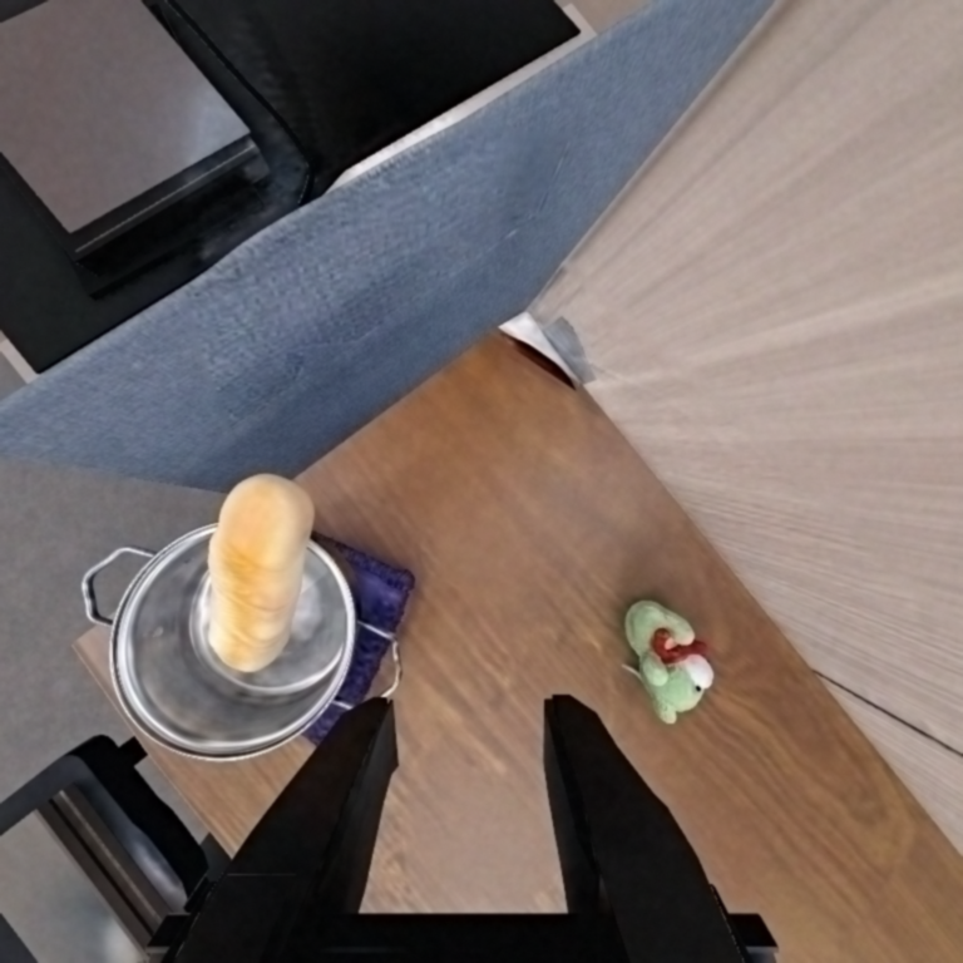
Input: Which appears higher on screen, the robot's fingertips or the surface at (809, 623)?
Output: In the picture, the surface at (809, 623) appears higher than the robot's fingertips.
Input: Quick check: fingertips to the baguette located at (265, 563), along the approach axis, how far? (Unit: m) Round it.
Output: 0.03 metres more.
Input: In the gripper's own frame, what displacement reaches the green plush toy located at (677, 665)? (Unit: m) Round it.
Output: Shift 0.12 metres right, 0.05 metres down and 0.08 metres forward.
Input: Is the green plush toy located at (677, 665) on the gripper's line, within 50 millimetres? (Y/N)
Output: N
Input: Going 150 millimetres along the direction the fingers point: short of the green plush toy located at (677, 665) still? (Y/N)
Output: N
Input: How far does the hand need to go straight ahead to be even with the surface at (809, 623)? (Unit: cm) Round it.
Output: Something like 9 centimetres.
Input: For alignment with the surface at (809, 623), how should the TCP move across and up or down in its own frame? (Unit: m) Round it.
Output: The alignment correction needed for the surface at (809, 623) in the gripper's own frame is 0.20 metres right and 0.03 metres down.
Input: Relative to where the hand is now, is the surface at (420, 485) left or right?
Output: left
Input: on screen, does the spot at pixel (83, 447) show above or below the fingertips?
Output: The spot at pixel (83, 447) appears above the fingertips in the camera image.
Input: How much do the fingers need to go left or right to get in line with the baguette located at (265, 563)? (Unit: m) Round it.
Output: From here, 0.08 metres left.
